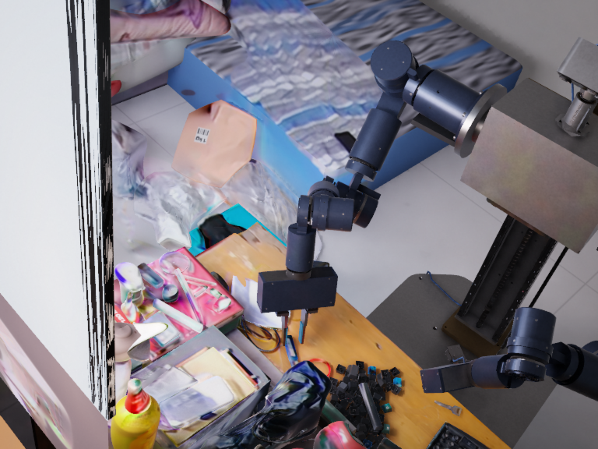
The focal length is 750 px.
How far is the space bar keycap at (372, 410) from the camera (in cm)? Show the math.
Physical size ≈ 10.7 cm
Edge pixels: (362, 382), (379, 430)
Apparent size = √((379 - 362)² + (430 - 382)²) = 51 px
Distance from the camera = focal length · physical size / apparent size = 750 · 10.7 / 51 = 157.4 cm
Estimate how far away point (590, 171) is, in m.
1.44
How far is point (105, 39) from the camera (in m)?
0.60
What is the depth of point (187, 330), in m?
1.54
